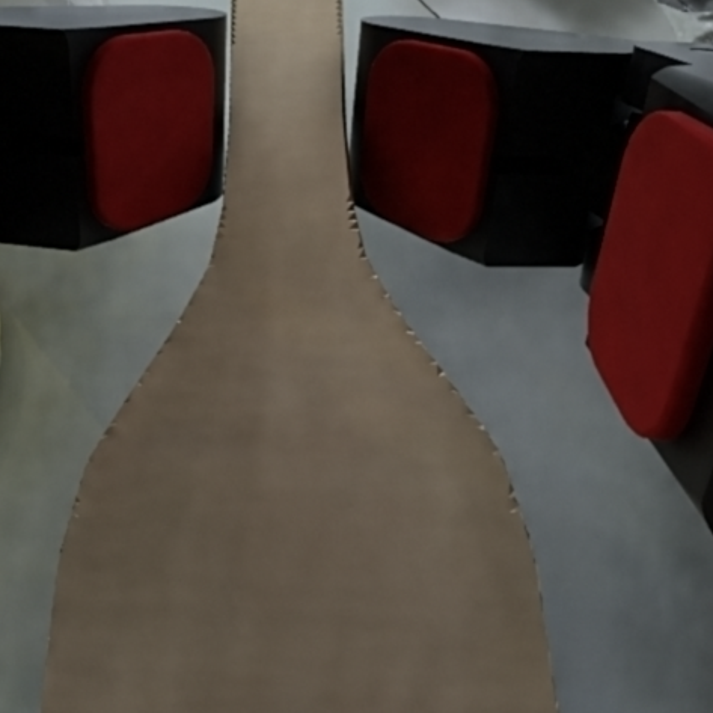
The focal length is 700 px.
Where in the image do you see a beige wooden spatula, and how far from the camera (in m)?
(219, 668), 0.104 m

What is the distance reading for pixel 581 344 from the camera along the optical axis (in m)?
0.178

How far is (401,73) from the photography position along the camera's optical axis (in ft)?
0.401

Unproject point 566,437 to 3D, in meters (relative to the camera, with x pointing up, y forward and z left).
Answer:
(-0.016, 0.168, -0.044)

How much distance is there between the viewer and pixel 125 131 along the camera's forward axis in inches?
4.34

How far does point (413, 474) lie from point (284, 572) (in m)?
0.023

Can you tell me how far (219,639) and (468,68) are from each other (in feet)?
0.308

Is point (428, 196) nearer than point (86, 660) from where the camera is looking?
No

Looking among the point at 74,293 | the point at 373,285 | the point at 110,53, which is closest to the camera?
the point at 110,53

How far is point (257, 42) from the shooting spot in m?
0.143

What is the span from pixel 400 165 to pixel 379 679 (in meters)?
0.082

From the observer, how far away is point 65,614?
0.346 ft

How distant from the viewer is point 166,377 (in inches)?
4.58

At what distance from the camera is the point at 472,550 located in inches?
4.26

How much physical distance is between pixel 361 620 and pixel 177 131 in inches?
3.31

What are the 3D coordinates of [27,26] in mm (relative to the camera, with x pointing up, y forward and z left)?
(51, 96, 51)

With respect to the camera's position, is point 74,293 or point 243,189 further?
point 74,293

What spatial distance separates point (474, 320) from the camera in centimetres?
18.3
